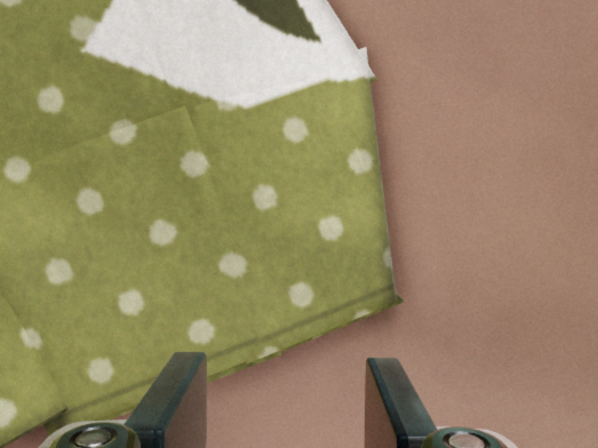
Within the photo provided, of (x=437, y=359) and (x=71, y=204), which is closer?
(x=71, y=204)

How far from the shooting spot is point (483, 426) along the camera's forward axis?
0.21m

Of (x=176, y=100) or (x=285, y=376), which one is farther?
(x=285, y=376)

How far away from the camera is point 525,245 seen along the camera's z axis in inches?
8.16

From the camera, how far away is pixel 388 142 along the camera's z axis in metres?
0.20

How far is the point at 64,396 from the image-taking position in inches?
7.26

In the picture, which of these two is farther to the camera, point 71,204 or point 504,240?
point 504,240

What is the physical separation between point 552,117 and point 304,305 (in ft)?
0.38

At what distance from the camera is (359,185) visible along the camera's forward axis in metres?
0.19

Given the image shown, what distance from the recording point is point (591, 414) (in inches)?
8.50

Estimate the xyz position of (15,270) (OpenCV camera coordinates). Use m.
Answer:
(-0.093, 0.015, 0.179)

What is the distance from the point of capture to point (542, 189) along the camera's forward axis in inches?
8.11

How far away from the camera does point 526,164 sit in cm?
20.5

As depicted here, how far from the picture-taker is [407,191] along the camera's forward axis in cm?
20.2

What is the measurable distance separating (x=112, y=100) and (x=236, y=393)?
0.370 ft

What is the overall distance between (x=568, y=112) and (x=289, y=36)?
4.24 inches

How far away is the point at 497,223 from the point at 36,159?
0.538 feet

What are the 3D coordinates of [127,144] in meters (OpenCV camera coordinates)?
(-0.056, -0.026, 0.179)

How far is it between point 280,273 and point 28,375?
8.8 cm

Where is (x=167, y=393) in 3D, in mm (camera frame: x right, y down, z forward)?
(-23, 29, 95)

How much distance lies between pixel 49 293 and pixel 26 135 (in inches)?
2.05
